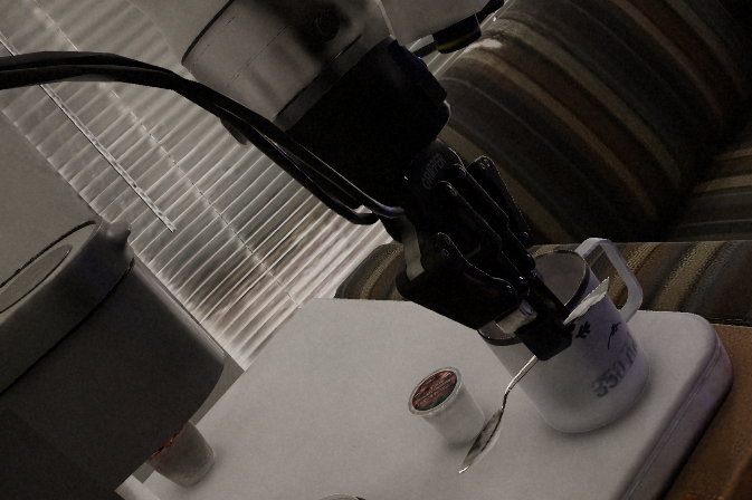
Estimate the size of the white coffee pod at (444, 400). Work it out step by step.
Physical span ≈ 6.2 cm
Endpoints: (423, 379), (478, 434)
Apparent span = √((478 − 423)² + (434 − 379)²) = 78 px
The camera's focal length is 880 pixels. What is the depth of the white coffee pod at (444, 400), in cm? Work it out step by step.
Distance = focal length × physical span ÷ apparent span = 880 × 6.2 ÷ 78 = 69.9 cm
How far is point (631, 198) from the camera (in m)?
1.167
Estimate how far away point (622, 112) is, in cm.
118.4
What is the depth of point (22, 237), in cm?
125.5
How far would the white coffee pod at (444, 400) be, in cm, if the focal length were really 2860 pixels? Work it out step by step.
Distance = focal length × physical span ÷ apparent span = 2860 × 6.2 ÷ 78 = 227.3 cm
